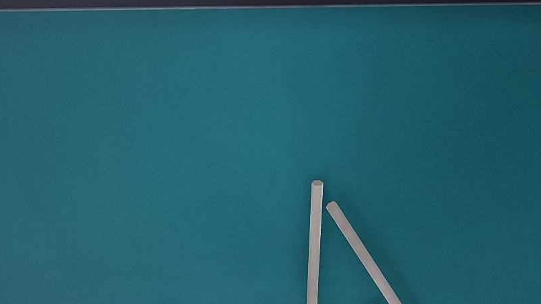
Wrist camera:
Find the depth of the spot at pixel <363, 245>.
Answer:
6.1in.
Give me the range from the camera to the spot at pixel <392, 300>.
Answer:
6.3in.
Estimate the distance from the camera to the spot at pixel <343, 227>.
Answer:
5.9in.
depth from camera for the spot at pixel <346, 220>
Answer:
5.9in.
